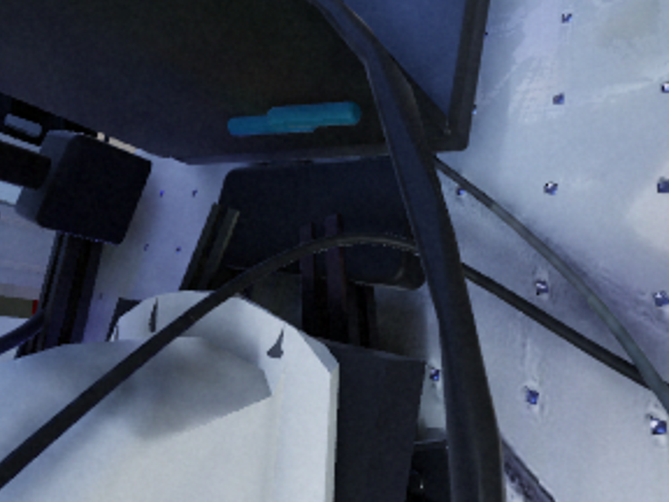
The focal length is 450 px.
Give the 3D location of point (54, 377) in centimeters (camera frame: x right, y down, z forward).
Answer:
(-7.9, 3.6, 15.0)

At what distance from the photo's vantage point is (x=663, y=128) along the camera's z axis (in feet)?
0.47

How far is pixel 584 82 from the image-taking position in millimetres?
165

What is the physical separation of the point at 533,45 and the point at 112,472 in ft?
0.70

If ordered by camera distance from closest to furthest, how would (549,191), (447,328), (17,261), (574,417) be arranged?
(447,328) → (574,417) → (549,191) → (17,261)

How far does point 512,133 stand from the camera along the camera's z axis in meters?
0.18

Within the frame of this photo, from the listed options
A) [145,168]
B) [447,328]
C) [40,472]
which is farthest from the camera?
[145,168]

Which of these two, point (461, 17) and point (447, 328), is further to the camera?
point (461, 17)

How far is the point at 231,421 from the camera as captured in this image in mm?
147

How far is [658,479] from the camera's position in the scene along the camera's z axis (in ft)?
0.42

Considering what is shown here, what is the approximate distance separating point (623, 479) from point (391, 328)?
0.332 ft

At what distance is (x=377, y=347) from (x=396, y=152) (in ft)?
0.49

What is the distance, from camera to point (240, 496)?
0.15m

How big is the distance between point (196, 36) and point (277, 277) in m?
0.14

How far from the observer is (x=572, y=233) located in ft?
0.52

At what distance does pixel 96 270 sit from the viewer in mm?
378

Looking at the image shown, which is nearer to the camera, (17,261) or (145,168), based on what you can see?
(145,168)

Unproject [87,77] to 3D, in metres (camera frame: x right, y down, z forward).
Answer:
(-0.103, -0.075, 0.206)

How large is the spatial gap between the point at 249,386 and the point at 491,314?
9.3 cm

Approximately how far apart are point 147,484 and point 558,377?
129mm

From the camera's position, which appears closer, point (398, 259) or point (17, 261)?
point (398, 259)

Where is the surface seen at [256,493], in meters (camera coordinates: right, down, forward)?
(-0.022, 0.075, 0.152)

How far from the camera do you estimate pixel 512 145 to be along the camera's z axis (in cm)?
18.0
